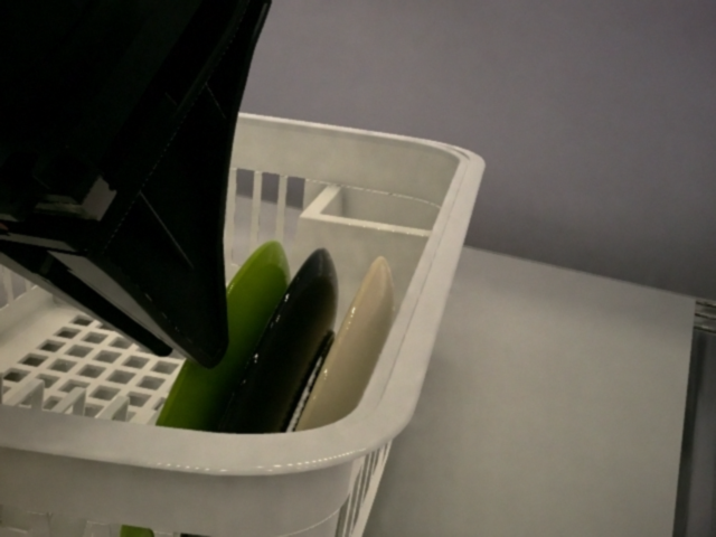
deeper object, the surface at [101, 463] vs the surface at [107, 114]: surface at [101, 463]
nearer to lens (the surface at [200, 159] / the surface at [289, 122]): surface at [200, 159]
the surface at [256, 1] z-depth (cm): 25.0
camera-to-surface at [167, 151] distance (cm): 24.8
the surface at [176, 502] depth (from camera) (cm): 24.1
